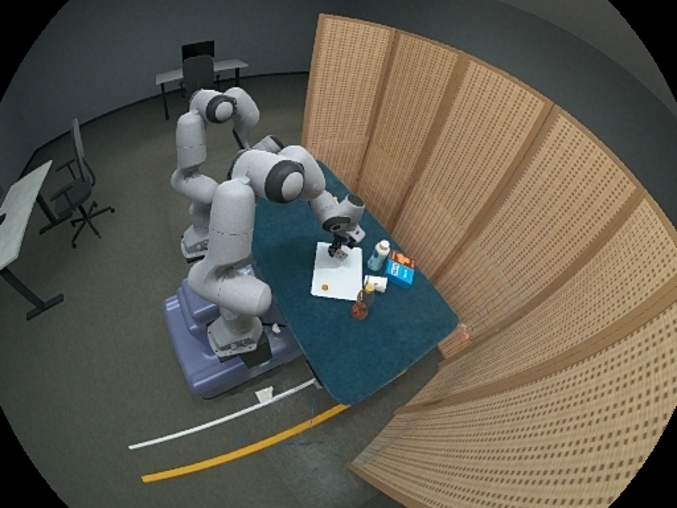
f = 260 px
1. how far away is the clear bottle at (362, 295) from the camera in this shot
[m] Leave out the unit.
0.929
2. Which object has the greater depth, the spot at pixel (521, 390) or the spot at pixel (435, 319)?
spot at pixel (435, 319)
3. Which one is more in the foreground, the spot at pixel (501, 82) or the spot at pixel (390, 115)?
spot at pixel (501, 82)
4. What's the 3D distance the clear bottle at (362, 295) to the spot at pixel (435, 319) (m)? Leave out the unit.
0.437
